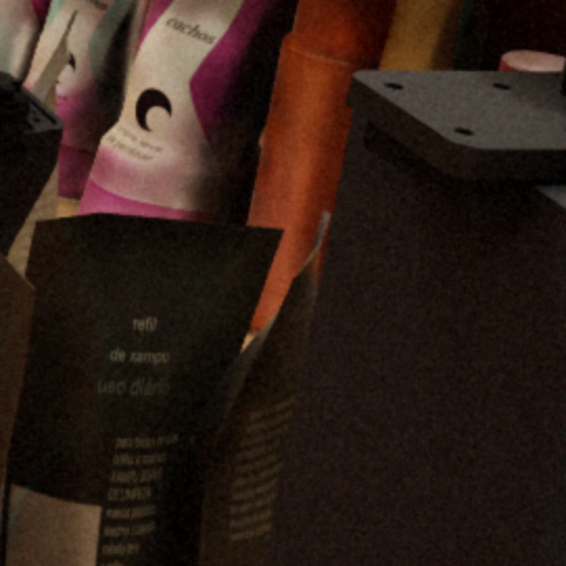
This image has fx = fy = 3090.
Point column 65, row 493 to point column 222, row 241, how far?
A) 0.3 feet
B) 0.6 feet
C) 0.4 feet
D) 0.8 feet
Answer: C)
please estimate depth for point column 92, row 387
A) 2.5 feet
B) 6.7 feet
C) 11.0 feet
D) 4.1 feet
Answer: D)
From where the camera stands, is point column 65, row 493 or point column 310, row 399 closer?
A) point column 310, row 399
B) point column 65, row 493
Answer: A)
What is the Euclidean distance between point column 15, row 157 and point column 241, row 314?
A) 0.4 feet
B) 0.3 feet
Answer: A)
